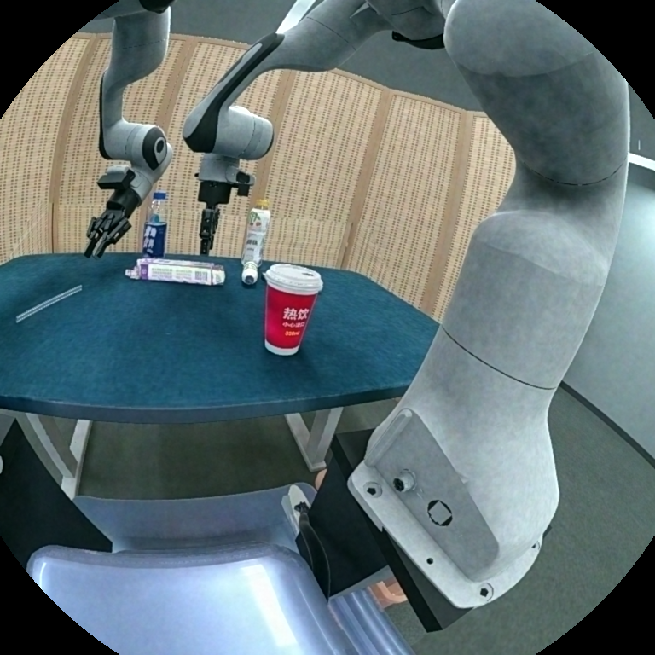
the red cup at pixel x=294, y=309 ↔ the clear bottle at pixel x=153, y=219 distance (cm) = 54.1
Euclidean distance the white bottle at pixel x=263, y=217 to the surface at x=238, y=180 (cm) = 24.3
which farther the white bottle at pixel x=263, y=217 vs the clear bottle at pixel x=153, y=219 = white bottle
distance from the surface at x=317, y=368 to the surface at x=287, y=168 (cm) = 109.1
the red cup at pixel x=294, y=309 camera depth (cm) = 35.2
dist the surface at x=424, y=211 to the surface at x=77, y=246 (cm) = 167.8
